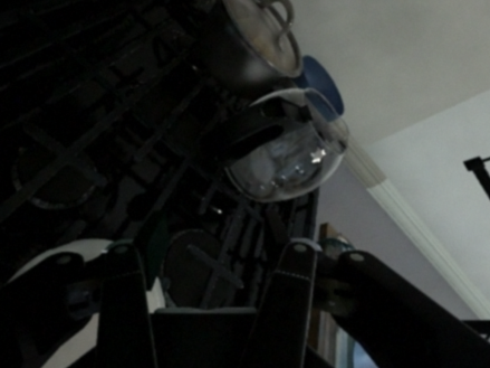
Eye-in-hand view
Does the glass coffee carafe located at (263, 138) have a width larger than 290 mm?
No.

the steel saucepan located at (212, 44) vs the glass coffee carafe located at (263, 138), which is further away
The steel saucepan.

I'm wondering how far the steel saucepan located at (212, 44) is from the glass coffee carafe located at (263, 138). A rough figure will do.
0.20 m.

